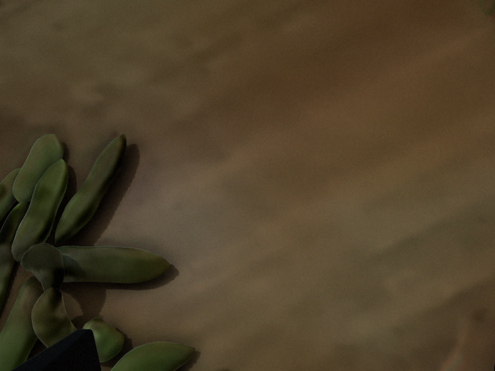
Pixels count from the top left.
Query: how far is the pod at 118,262 in front of gripper along the direction its pointing
[cm] Use a full sentence.
Result: Only counting the approach direction, the pod at 118,262 is forward of the fingertip plane by 5.8 cm.
Query: How much distance separates the camera from the spot at pixel 263,130, in cm? Use a full sentence.
Result: The depth at the spot at pixel 263,130 is 19.4 cm.
Query: Is the spot at pixel 25,116 less than 10 cm away from the gripper tips or not? True or false?
Result: False
